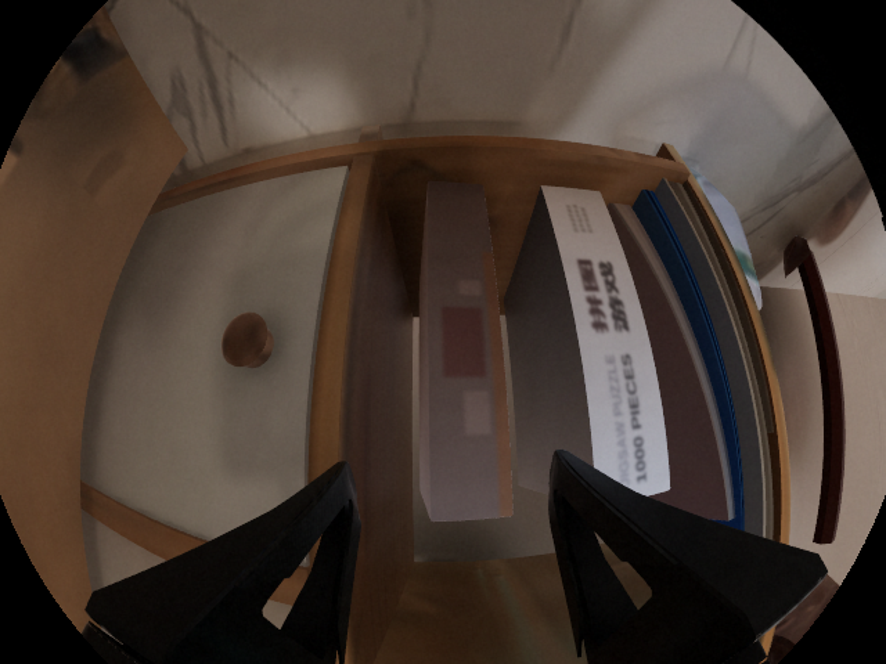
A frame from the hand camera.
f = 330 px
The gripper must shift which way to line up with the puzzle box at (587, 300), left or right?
Right.
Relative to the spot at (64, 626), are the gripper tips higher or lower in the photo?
Higher.
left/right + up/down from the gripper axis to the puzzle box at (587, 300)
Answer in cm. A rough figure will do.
8 cm right, then 3 cm up.
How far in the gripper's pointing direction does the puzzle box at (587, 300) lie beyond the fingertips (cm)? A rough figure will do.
10 cm.
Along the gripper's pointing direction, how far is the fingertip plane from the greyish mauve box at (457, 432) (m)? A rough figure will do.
0.05 m.
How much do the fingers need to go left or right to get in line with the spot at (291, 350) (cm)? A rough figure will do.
7 cm left.
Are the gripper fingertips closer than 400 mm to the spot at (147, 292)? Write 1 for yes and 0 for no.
1
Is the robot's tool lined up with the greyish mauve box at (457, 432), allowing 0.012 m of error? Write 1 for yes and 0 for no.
0
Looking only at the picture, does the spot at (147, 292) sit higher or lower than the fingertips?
Higher.
